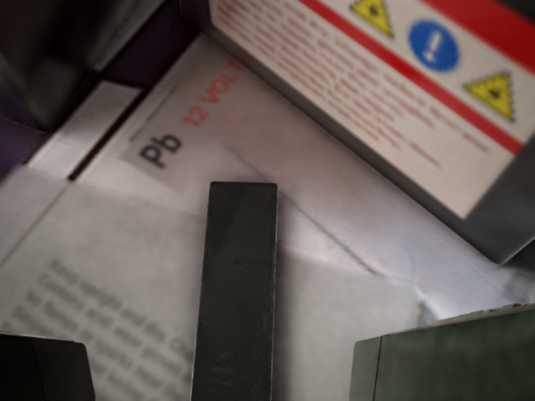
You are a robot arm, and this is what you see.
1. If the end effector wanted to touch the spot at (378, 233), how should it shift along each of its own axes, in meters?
0.034 m right, 0.015 m down, 0.054 m forward.
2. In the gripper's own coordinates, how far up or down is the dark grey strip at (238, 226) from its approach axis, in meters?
0.010 m down.
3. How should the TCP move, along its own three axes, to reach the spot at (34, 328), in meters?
0.045 m left, 0.029 m down, 0.037 m forward.
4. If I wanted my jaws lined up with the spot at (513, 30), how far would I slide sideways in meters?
0.044 m right.
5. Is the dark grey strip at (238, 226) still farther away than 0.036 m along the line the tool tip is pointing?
Yes.
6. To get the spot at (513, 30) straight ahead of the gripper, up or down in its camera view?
Up.
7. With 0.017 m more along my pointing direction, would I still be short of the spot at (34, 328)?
Yes.
